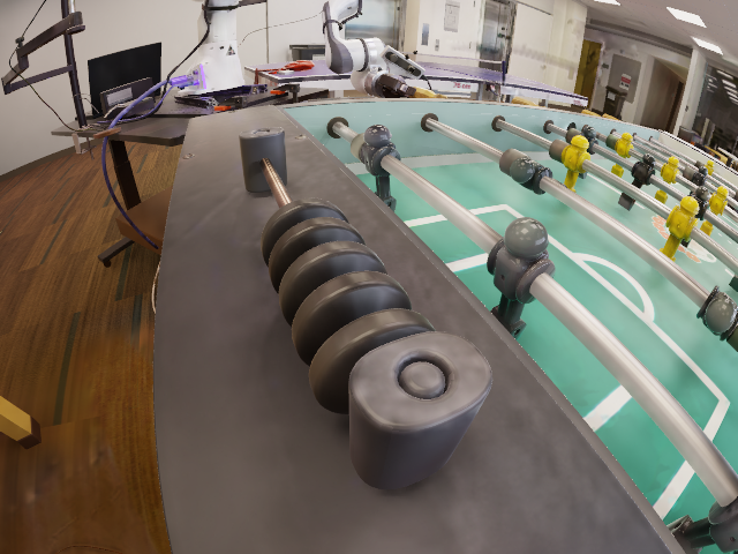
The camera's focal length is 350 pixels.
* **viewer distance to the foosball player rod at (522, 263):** 18.7 cm
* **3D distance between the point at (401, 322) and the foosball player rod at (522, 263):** 14.7 cm
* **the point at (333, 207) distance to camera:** 10.8 cm
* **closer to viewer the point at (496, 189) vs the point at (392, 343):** the point at (392, 343)
